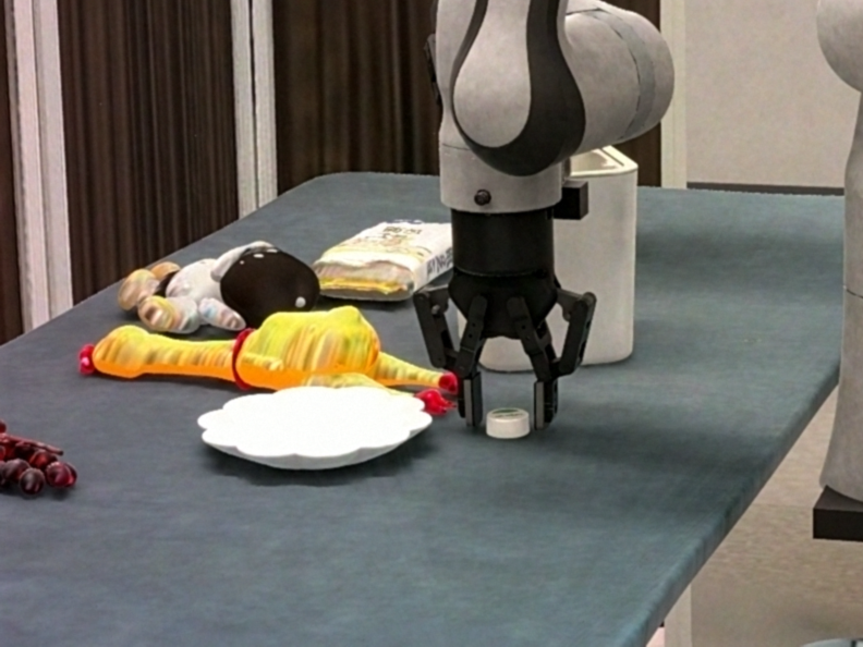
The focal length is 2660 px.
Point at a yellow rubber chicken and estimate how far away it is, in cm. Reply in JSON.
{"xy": [308, 358], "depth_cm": 205.2}
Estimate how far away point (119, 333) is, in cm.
213.3
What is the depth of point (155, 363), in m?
2.128
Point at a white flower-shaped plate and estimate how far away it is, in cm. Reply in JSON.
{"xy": [301, 419], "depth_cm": 200.8}
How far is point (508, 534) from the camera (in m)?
1.775
